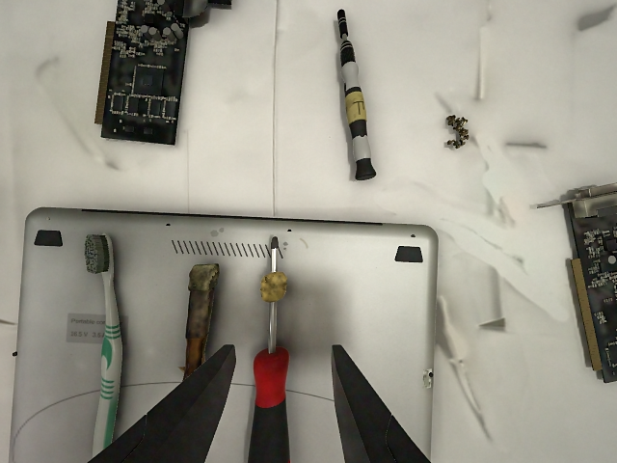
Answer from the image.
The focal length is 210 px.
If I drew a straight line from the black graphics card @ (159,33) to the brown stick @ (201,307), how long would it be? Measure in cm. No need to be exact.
23 centimeters
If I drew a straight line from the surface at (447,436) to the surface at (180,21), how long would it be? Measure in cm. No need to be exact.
41 centimeters
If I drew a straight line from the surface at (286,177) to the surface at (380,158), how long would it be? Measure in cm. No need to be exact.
8 centimeters
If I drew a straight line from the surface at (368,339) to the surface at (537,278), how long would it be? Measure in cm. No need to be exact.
16 centimeters
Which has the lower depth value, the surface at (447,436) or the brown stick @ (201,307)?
The brown stick @ (201,307)
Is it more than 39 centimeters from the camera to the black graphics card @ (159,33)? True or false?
False
